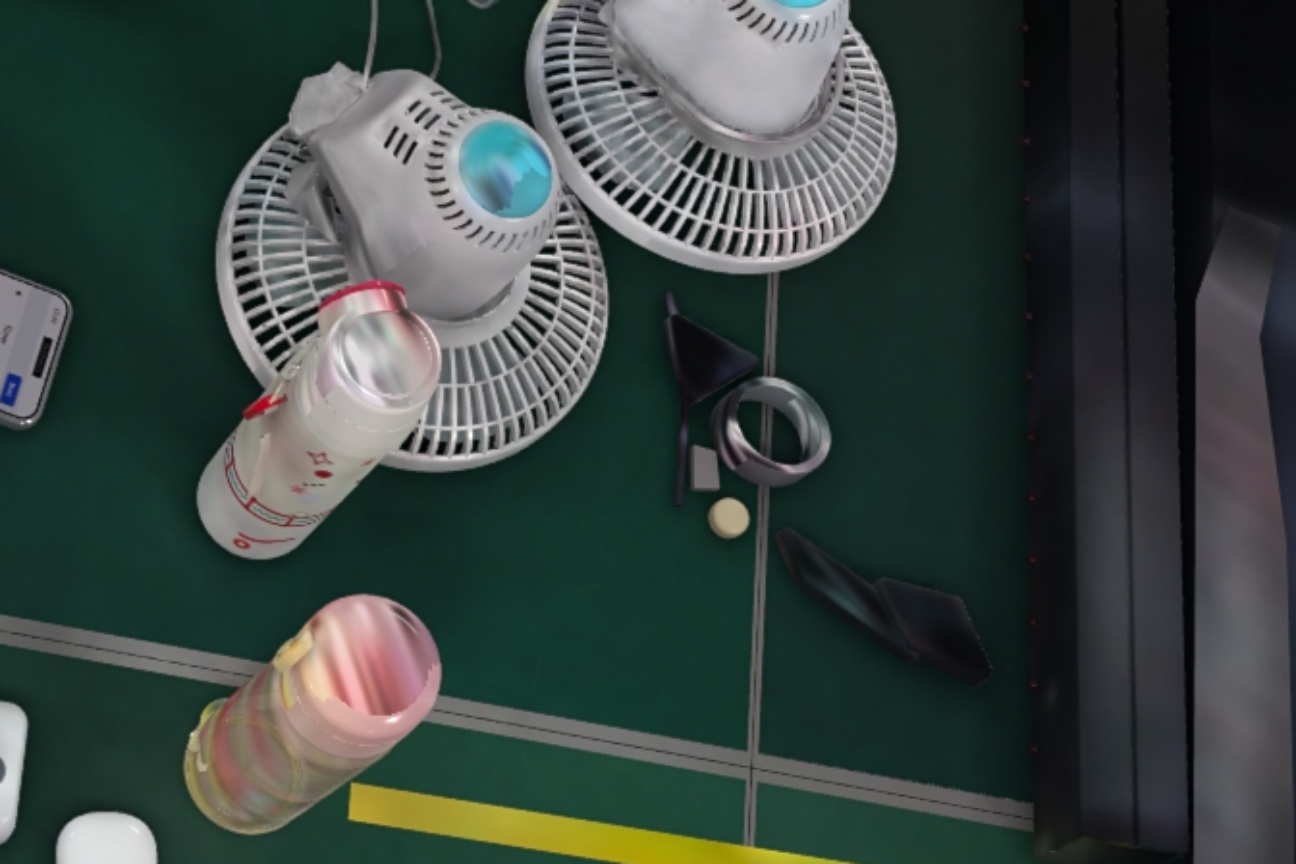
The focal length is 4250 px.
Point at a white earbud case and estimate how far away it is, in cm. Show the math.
Pixel: (112, 855)
Edge pixels: (56, 858), (156, 858)
Apparent size = 156 − 56 = 100 px
Real size ≈ 5.2 cm
Depth = focal length × real size / apparent size = 4250 × 5.2 / 100 = 221.0 cm
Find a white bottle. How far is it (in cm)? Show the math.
Pixel: (332, 444)
Edge pixels: (268, 385), (377, 463)
Apparent size = √((377 − 268)² + (463 − 385)²) = 134 px
Real size ≈ 6.8 cm
Depth = focal length × real size / apparent size = 4250 × 6.8 / 134 = 215.7 cm
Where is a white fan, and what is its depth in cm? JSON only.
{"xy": [693, 0], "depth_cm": 232.8}
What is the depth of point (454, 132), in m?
2.204
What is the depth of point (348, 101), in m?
2.275
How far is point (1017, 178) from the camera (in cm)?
250.4
